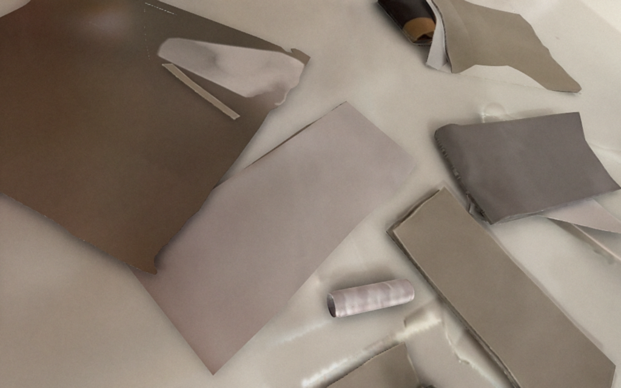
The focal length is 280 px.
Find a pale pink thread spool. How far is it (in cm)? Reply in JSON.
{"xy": [354, 304], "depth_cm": 16.5}
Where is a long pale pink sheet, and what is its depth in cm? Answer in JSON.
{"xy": [232, 293], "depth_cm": 16.4}
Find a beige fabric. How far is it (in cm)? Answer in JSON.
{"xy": [479, 46], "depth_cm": 37.0}
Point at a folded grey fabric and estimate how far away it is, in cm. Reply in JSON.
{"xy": [500, 184], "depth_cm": 24.0}
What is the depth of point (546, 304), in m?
0.21
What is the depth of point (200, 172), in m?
0.19
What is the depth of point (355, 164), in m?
0.23
